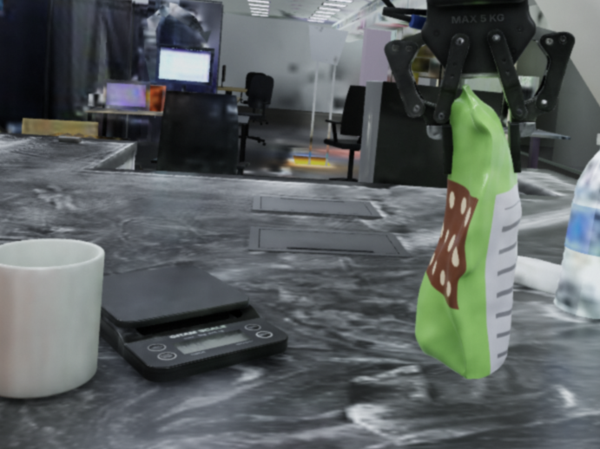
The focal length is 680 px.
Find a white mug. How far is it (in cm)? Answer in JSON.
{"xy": [56, 289], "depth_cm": 47.9}
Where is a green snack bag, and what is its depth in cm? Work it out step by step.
Pixel: (447, 320)
Edges: (458, 373), (484, 103)
Span in the image = √((484 − 458)² + (373 − 103)²) = 271 px
Real span ≈ 19.0 cm
Distance from the camera = focal length × real span / span in the image = 680 × 19.0 / 271 = 47.7 cm
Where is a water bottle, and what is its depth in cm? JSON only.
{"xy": [584, 235], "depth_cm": 76.9}
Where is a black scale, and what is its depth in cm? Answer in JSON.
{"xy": [168, 334], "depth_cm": 58.0}
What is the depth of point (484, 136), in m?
0.445
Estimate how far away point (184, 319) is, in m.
0.606
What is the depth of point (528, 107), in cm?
49.9
